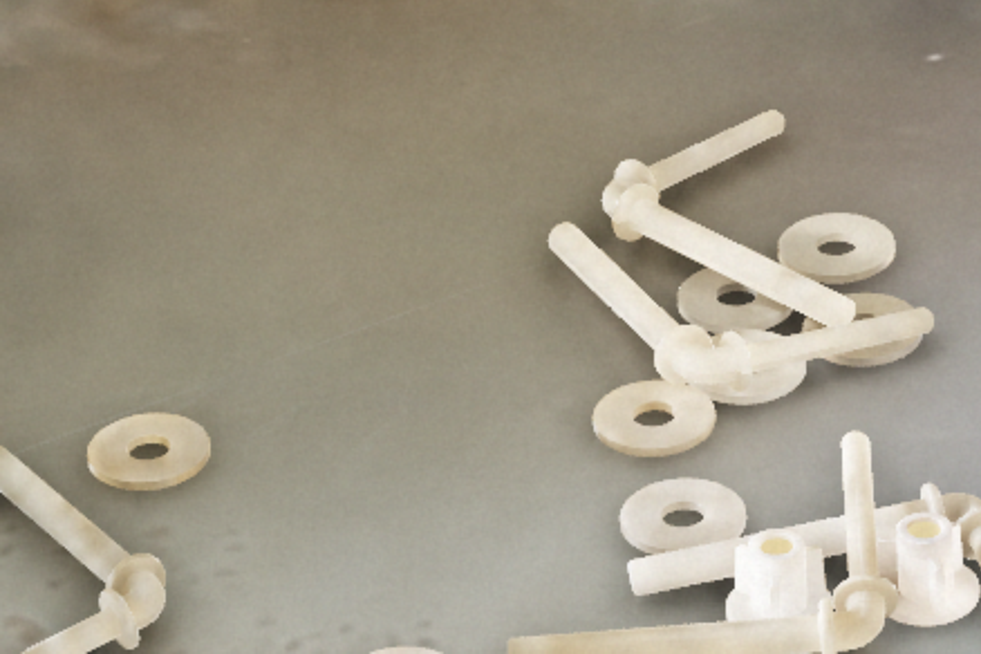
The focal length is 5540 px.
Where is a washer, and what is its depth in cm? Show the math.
Position in the image: (648, 538)
Edges: (620, 526), (741, 500)
Size in pixels = √((741 − 620)² + (526 − 500)²) = 124 px
Physical size ≈ 2.9 cm
Depth = focal length × physical size ÷ size in pixels = 5540 × 2.9 ÷ 124 = 129.6 cm
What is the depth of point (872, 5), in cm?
146.4
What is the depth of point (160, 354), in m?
1.34
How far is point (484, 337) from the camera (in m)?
1.34
